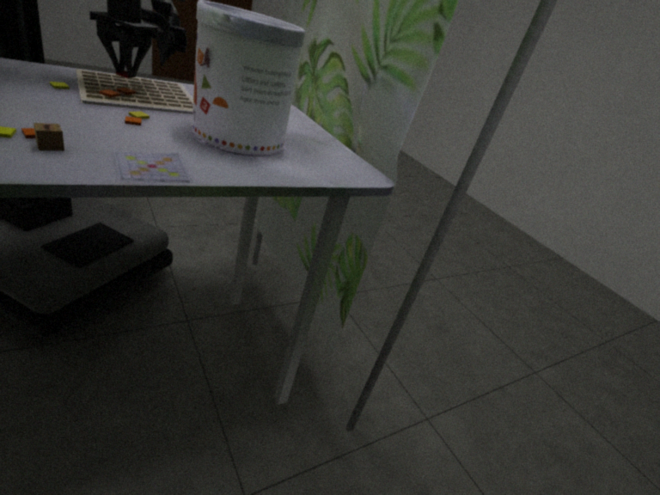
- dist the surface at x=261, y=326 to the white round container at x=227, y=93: 92 centimetres
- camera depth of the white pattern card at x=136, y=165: 57 centimetres
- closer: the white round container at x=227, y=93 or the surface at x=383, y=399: The white round container at x=227, y=93
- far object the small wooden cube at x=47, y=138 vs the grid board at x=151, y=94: The grid board
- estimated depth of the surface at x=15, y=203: 115 centimetres
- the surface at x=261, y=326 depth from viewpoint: 139 centimetres
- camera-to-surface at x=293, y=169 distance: 71 centimetres
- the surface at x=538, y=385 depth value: 149 centimetres
